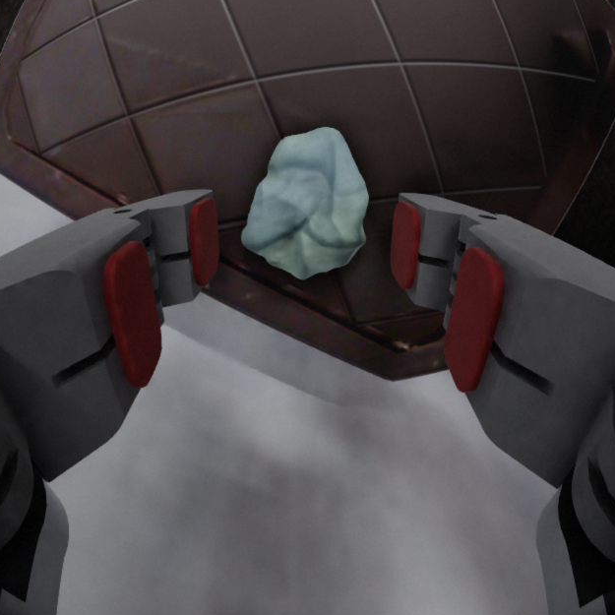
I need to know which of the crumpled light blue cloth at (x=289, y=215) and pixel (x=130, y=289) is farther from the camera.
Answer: the crumpled light blue cloth at (x=289, y=215)
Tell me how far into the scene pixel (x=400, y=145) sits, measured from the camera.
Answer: 13.8 cm
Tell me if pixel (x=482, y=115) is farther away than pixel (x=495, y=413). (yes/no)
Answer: yes
